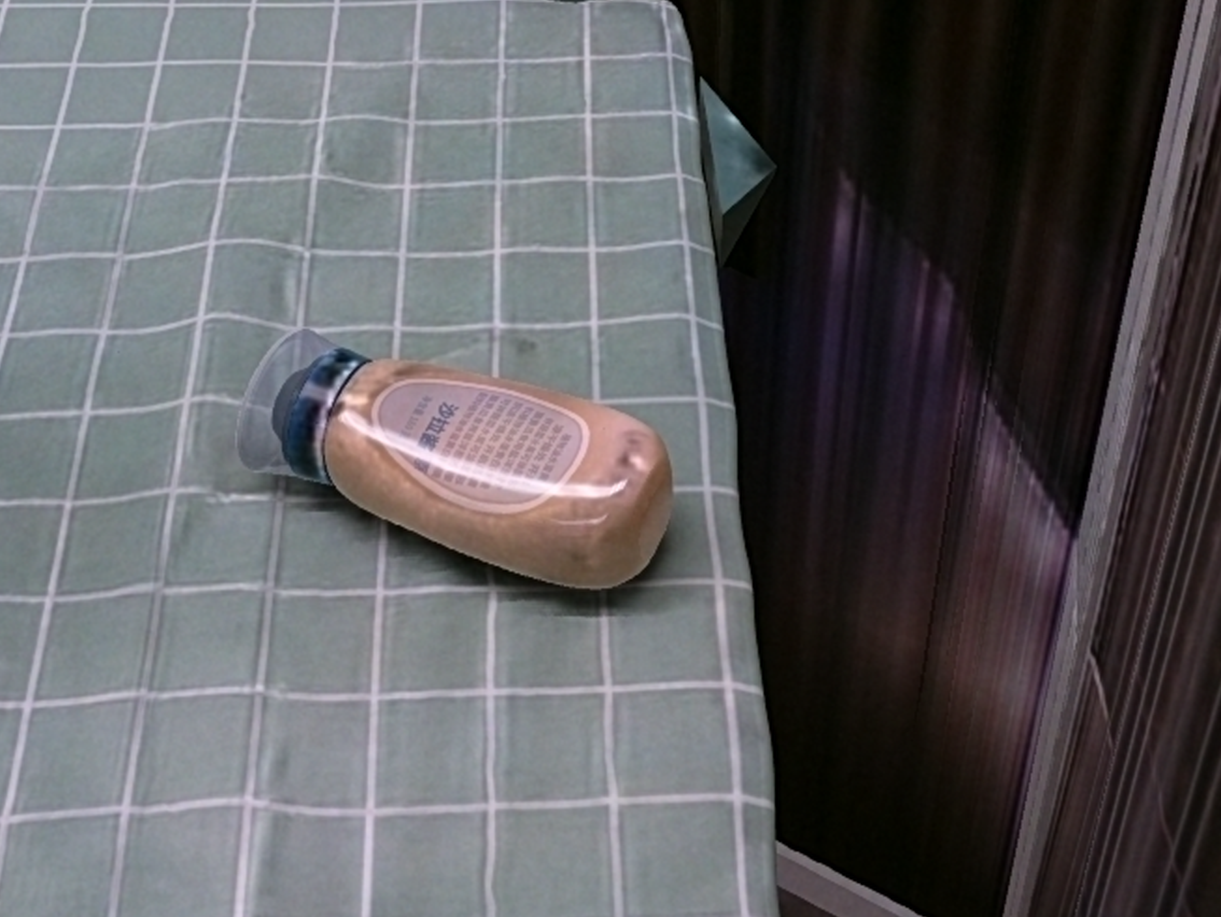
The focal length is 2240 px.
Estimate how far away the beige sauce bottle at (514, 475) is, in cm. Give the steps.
Actual size ≈ 15.7 cm
Edge pixels: (243, 398), (668, 519)
Size in pixels = √((668 − 243)² + (519 − 398)²) = 442 px
Distance = focal length × actual size / size in pixels = 2240 × 15.7 / 442 = 79.6 cm
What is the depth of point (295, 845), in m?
0.697
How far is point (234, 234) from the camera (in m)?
0.909
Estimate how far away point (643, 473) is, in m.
0.755
